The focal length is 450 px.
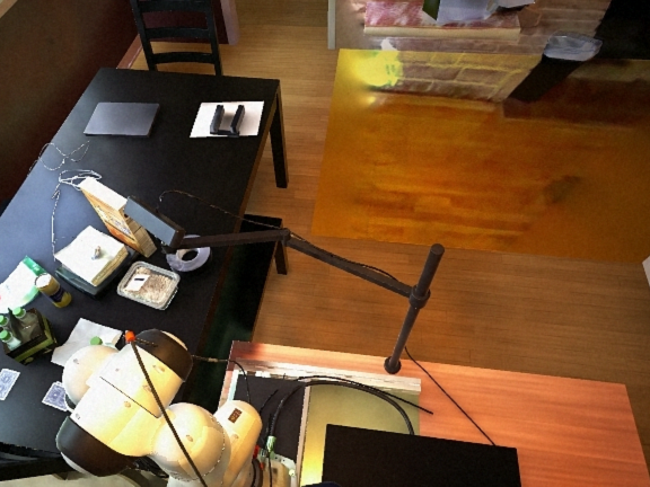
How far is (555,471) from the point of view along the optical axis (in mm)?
1266

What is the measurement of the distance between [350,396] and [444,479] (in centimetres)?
34.1

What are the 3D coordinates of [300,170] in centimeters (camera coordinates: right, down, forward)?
(-15.7, -46.0, 284.2)

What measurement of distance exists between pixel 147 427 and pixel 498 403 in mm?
1080

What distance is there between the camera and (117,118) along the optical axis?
6.573ft

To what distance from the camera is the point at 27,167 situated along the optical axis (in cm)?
253.1

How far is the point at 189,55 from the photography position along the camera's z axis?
2.353 meters

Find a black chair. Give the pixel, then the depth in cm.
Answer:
[209, 32], 224.3 cm

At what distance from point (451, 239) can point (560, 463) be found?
141.6 centimetres

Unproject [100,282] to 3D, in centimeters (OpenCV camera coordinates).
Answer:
(-77.7, 13.5, 151.1)

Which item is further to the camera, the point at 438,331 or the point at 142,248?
the point at 438,331

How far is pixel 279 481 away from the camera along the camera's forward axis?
1.115 m

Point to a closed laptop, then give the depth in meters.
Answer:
[120, 123], 1.987 meters

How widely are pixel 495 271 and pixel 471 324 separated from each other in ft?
1.155

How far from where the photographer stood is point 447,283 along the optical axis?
7.848ft

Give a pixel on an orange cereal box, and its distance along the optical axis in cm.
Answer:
(105, 206), 142.8 cm

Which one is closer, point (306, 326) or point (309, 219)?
point (306, 326)

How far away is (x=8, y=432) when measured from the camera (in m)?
1.269

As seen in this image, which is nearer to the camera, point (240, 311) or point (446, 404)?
point (446, 404)

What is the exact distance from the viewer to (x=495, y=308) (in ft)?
7.592
